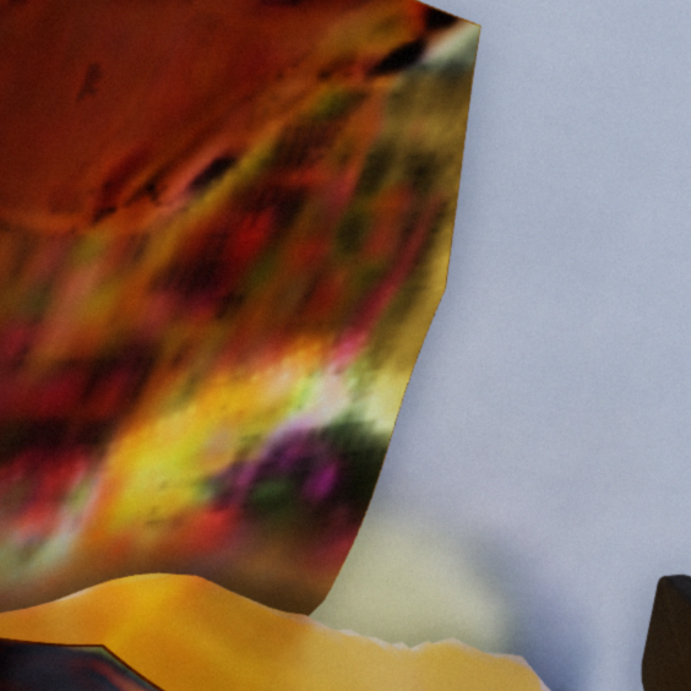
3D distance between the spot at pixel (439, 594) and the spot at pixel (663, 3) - 3 inches
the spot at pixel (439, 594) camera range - 5 inches
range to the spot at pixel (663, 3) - 6 inches
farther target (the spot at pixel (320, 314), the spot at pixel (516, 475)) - The spot at pixel (516, 475)
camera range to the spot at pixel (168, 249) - 4 inches
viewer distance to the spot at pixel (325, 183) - 4 inches
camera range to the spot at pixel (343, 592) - 5 inches
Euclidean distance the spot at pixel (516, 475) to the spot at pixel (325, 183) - 2 inches
